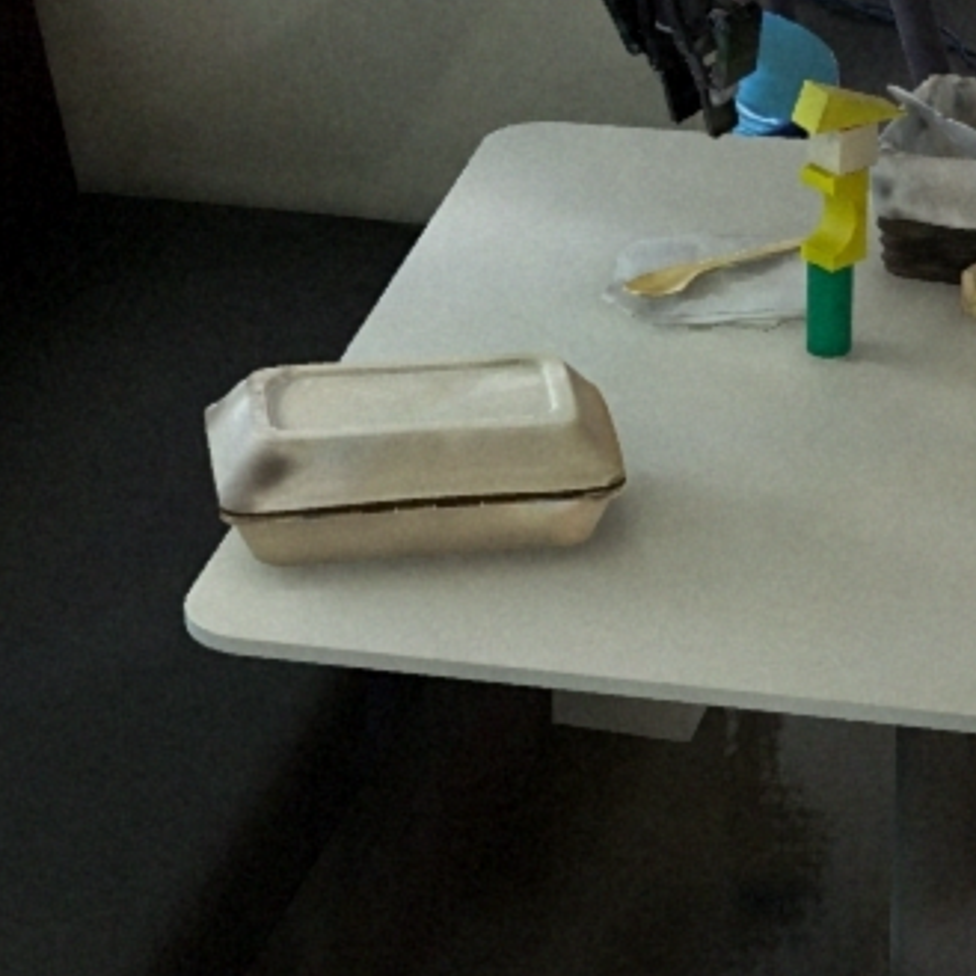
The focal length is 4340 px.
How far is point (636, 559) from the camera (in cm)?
246.6
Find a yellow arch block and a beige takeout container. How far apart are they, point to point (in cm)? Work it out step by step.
Yellow arch block: at (846, 218), depth ≈ 265.4 cm
Beige takeout container: at (431, 431), depth ≈ 244.6 cm
Difference in the image plane ≈ 29.6 cm
Depth difference = 265.4 − 244.6 = 20.8 cm
Distance = √(difference in the image plane² + depth difference²) = √(29.6² + 20.8²) = 36.2 cm
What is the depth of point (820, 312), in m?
2.672
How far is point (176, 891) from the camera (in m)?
2.676
